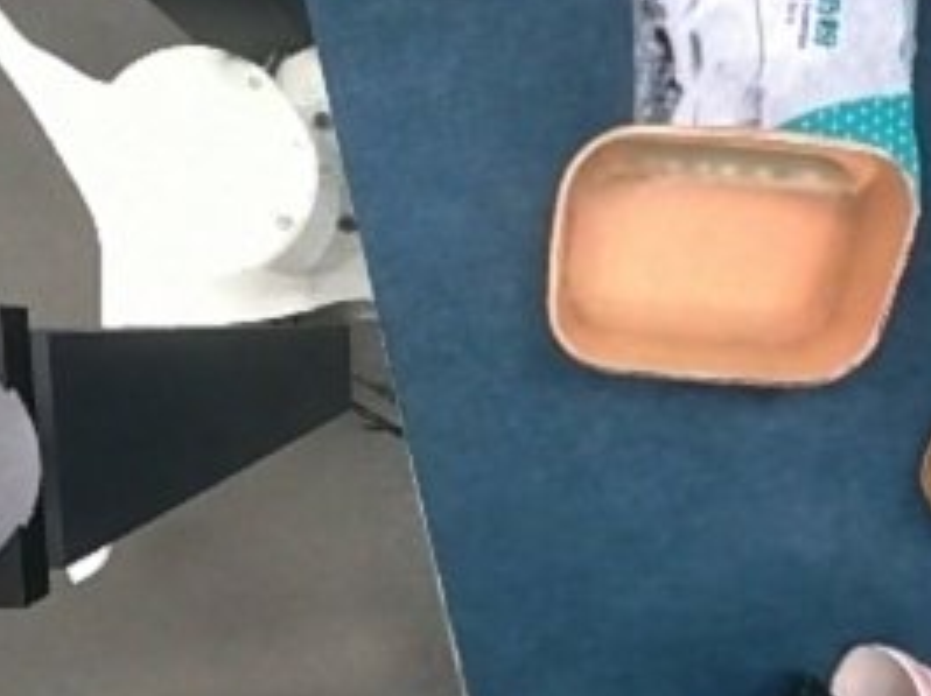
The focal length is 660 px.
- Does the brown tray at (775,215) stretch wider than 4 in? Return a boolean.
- true
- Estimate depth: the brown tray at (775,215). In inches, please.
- 13.4 in
